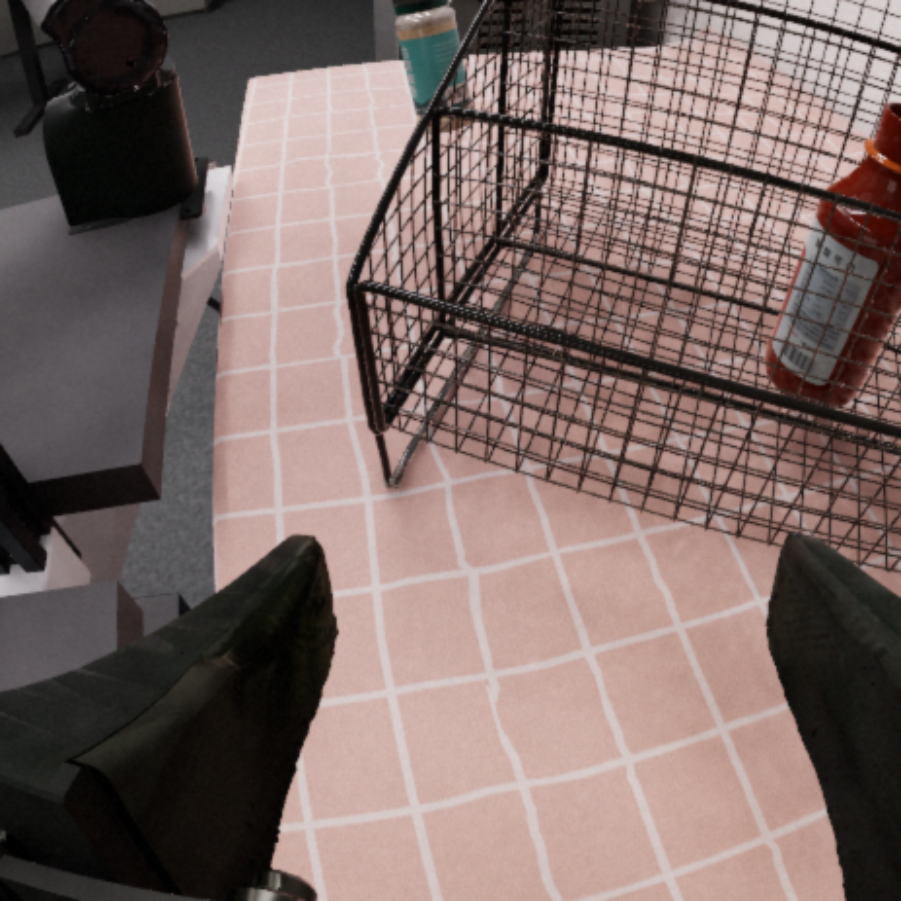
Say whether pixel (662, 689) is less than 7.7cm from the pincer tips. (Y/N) N
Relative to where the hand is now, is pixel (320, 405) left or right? Left
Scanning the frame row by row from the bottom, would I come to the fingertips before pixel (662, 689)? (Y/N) N
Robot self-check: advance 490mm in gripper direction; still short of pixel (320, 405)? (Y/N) N
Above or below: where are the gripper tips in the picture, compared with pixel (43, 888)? Above
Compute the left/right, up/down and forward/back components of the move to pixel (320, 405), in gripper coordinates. 11.6cm left, 5.7cm down and 22.2cm forward
